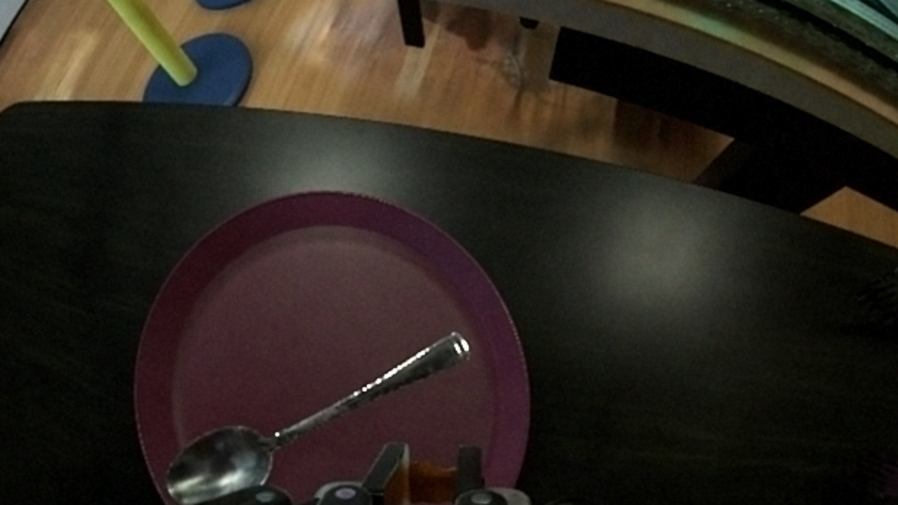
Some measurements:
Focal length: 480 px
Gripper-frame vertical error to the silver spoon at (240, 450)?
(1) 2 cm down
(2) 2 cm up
1
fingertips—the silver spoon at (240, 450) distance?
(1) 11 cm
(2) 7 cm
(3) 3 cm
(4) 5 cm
1
